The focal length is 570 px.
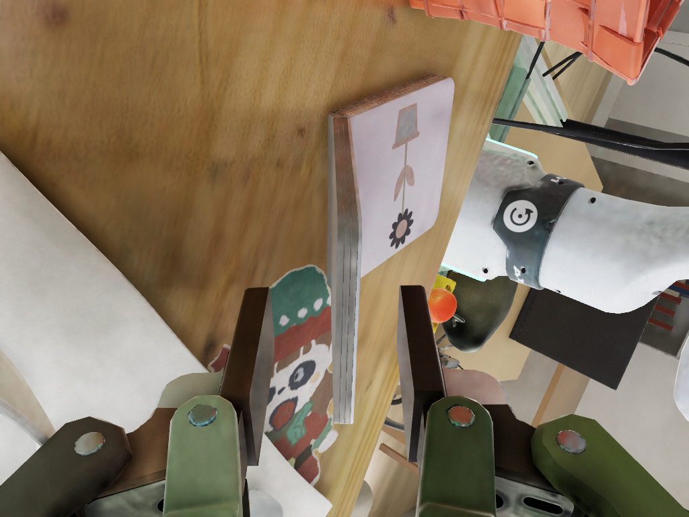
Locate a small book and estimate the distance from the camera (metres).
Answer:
(375,200), 0.220 metres

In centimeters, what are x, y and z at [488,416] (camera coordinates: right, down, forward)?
(2.6, 2.8, 10.3)

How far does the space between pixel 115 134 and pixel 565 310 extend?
51.59 inches

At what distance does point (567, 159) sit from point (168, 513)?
127.5cm

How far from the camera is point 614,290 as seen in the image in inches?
20.79

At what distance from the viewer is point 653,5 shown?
6.94 inches

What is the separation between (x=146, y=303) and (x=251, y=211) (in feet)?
0.159

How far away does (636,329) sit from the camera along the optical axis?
1.198 metres

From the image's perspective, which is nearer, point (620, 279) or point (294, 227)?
point (294, 227)

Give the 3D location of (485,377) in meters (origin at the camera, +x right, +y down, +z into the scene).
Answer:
(0.029, 0.025, 0.118)

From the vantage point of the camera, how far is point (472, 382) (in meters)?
0.117

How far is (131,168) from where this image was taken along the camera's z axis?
140 millimetres

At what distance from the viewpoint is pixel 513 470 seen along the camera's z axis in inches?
3.92

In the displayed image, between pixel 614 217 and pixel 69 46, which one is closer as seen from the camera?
pixel 69 46

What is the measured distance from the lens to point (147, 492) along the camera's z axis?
0.327ft

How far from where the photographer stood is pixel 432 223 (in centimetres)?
26.8

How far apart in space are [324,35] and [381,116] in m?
0.037

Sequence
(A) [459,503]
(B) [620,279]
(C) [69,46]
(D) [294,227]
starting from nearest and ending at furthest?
(A) [459,503], (C) [69,46], (D) [294,227], (B) [620,279]
